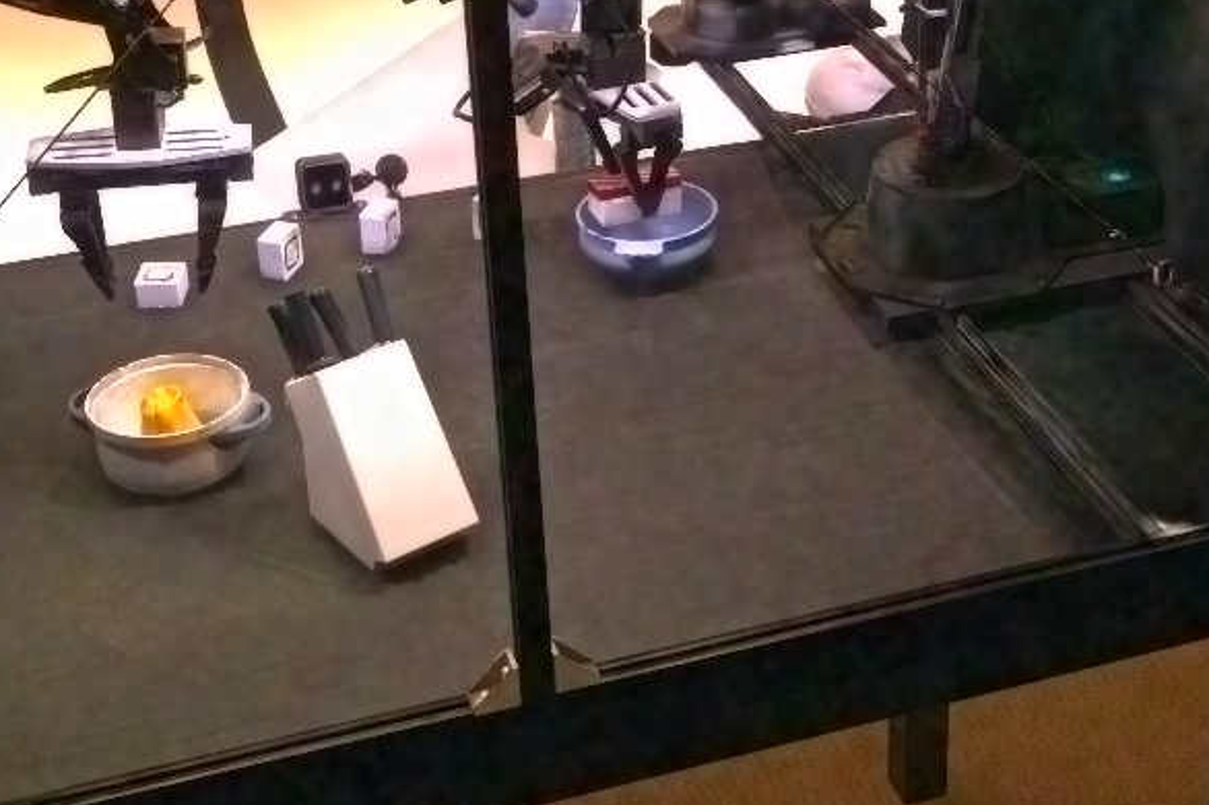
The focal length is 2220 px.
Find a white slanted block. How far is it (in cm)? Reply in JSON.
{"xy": [390, 477], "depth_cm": 150.2}
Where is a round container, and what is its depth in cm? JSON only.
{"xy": [207, 446], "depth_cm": 159.1}
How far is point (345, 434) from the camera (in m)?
1.49
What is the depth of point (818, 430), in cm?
166.2
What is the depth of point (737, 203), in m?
2.01
